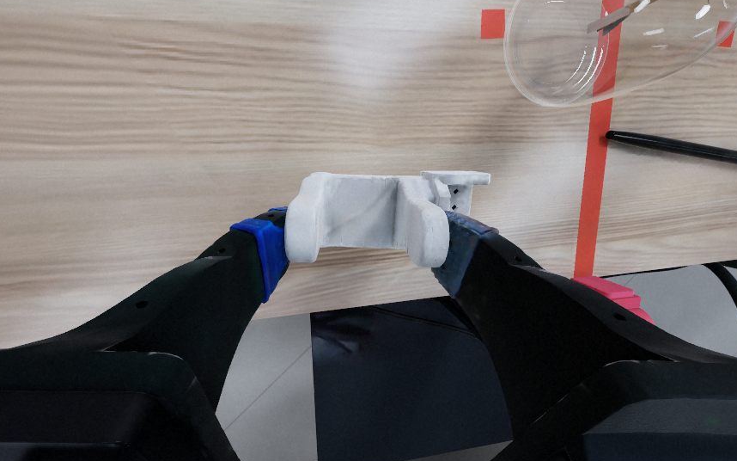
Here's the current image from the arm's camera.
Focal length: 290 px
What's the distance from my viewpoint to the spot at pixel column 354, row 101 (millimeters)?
Approx. 202 millimeters.

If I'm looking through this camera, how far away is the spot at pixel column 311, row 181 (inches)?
Approx. 5.2 inches.

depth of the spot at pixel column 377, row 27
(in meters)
Approx. 0.195 meters.

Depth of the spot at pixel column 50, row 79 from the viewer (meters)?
Approx. 0.158 meters.

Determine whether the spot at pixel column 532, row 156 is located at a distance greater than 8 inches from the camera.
Yes.

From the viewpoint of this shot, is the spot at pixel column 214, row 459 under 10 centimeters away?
Yes.

